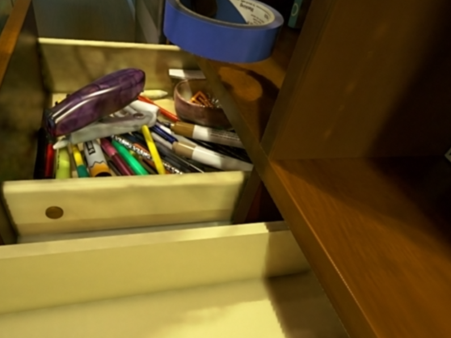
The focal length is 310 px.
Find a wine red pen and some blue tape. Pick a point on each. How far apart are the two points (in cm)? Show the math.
Wine red pen: pixel (119, 161), depth ≈ 35.2 cm
Blue tape: pixel (257, 21), depth ≈ 28.0 cm
Offset across the image ≈ 18.0 cm
Depth offset = 35.2 - 28.0 = 7.2 cm
Distance = sqrt(offset across the image^2 + depth offset^2) = sqrt(18.0^2 + 7.2^2) = 19.4 cm
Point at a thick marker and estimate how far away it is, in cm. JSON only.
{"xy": [91, 153], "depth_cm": 34.2}
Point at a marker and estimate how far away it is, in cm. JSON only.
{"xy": [188, 148], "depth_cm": 36.6}
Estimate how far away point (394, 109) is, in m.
0.210
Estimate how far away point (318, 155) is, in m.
0.225
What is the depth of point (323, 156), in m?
0.227
